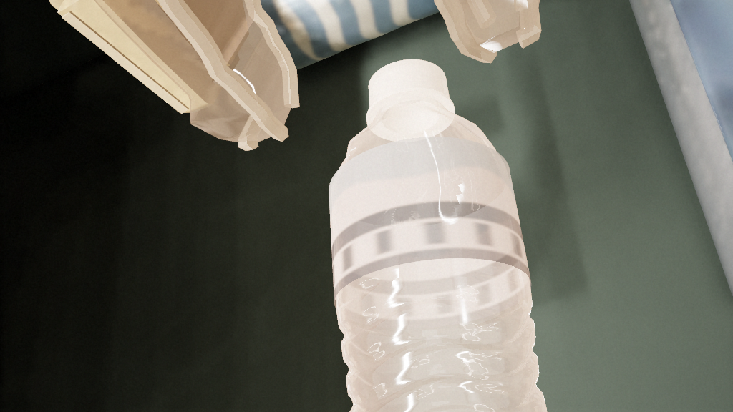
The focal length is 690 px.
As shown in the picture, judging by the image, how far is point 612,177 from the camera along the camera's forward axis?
9.36 inches

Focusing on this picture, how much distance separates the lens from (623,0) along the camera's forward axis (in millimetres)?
264

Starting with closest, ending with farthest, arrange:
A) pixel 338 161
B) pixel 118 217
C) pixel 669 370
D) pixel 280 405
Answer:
pixel 669 370 < pixel 280 405 < pixel 338 161 < pixel 118 217

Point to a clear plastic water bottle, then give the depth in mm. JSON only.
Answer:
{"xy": [410, 313], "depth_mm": 185}

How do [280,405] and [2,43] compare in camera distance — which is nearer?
[280,405]

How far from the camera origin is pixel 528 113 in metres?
0.263

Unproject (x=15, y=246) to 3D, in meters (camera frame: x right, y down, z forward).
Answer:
(-0.194, 0.022, 0.382)

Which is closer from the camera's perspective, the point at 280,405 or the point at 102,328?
the point at 280,405

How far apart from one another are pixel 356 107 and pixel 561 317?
132 mm

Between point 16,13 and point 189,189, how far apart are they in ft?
0.499

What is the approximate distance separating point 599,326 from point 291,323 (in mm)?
119

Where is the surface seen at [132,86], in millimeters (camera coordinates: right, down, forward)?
(-133, -68, 390)

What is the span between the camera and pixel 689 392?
201mm

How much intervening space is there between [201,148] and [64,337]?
11.3cm

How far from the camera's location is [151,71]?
133mm

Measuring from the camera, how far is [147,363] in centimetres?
30.3

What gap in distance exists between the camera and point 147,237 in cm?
33.5

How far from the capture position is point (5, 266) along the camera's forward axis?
1.242ft
